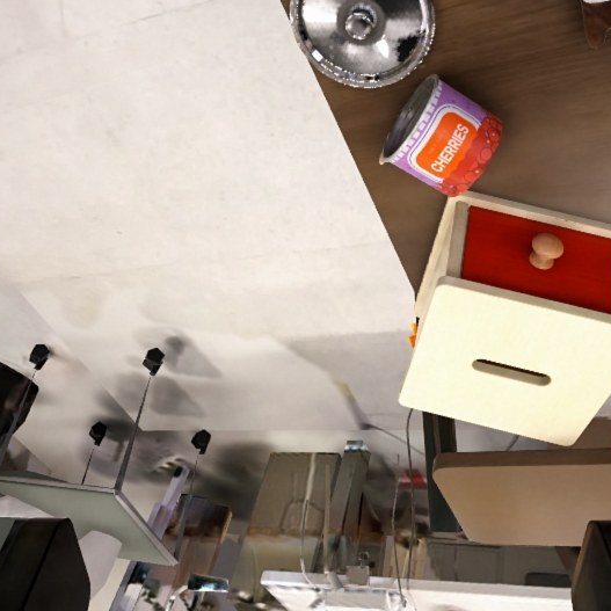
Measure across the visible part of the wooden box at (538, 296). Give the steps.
Actual span ≈ 18.2 cm
Edge pixels: (505, 431), (559, 212)
Span in the image = √((559 − 505)² + (431 − 212)²) = 226 px
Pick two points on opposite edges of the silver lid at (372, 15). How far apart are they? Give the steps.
Actual span ≈ 9.8 cm
Edge pixels: (289, 15), (435, 15)
Span in the image = 435 − 289 = 146 px
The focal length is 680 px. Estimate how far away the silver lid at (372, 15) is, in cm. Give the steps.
Distance = focal length × actual span ÷ span in the image = 680 × 9.8 ÷ 146 = 45.6 cm
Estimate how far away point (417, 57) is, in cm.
46.4
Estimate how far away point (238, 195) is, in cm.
156.3
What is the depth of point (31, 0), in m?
1.324
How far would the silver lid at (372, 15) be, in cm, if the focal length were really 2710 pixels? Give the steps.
Distance = focal length × actual span ÷ span in the image = 2710 × 9.8 ÷ 146 = 181.9 cm
